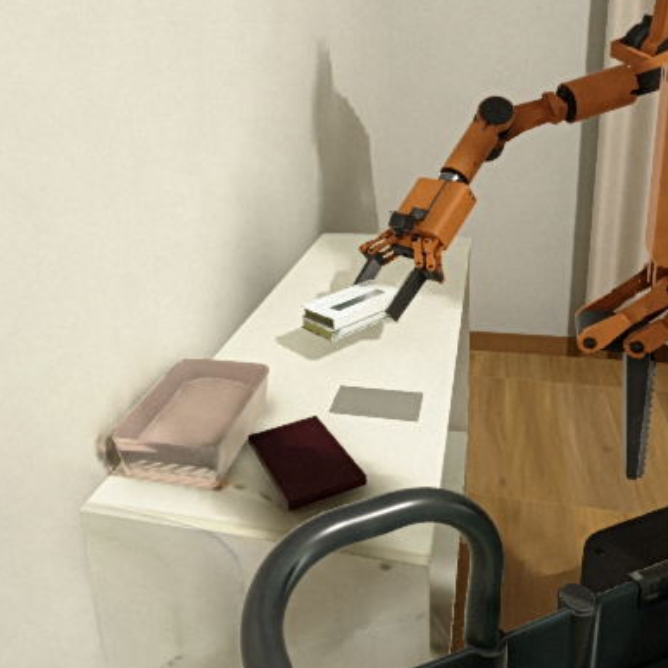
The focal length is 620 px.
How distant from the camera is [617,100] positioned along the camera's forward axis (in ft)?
2.83

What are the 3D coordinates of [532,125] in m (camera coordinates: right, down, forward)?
(0.282, -0.299, 0.871)

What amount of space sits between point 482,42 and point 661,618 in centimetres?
175.7

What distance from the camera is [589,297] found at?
6.511ft

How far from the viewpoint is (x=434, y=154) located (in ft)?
6.53

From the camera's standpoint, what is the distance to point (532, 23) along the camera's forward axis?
175.9cm

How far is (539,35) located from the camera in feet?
5.81

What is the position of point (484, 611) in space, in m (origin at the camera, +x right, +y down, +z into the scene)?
(0.080, 0.146, 0.364)

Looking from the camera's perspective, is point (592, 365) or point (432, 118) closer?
point (432, 118)

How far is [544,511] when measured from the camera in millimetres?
1528

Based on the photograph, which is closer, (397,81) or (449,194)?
(449,194)

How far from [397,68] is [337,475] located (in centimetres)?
166.5

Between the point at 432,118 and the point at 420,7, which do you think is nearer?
the point at 420,7

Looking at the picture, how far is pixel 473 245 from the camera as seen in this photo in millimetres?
2096

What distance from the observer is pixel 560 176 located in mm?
1935

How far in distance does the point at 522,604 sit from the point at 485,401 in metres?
0.73

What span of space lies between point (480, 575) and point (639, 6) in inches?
71.57

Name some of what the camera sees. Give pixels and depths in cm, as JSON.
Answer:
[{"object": "dark red block", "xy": [306, 478], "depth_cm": 55.1}, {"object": "white box", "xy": [361, 297], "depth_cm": 79.8}, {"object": "pink plastic basket", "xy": [201, 432], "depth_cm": 57.9}, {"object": "flat grey rectangle", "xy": [347, 396], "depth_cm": 68.3}]
